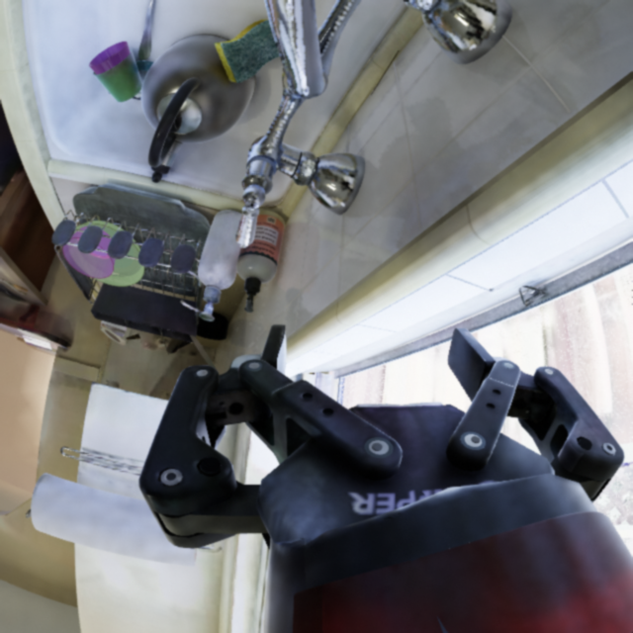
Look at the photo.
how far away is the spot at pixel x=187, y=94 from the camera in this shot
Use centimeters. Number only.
32.1
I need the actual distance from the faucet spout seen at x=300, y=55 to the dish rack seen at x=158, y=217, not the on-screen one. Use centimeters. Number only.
50.4
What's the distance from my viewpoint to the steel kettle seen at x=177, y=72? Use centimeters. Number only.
33.8
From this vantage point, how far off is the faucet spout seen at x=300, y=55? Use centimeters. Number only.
14.6
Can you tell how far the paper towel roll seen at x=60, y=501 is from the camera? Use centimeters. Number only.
33.2
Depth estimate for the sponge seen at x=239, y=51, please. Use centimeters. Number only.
33.7
